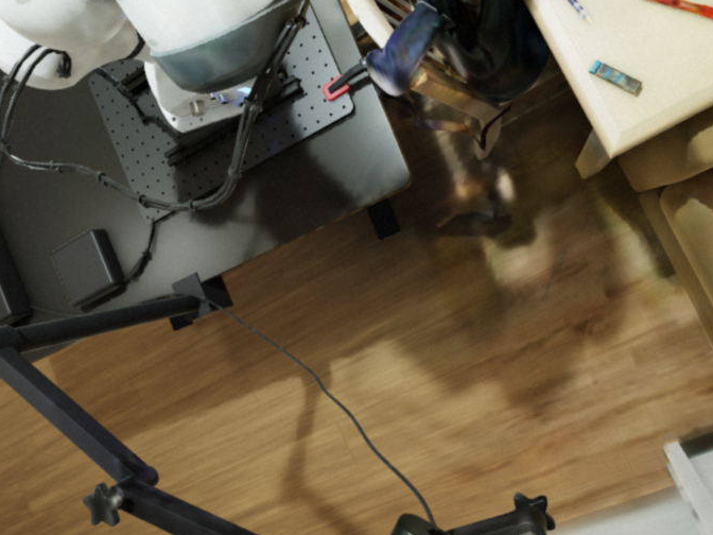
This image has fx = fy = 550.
- point (552, 17) camera range: 820 millimeters
- sensor-to-backpack at (473, 19) distance: 807 millimeters
- line length point (409, 103) to the backpack at (473, 19): 161 millimeters
- estimated depth of the dark grey box at (87, 276): 1068 millimeters
- point (409, 103)-point (671, 65) closer to camera: point (671, 65)
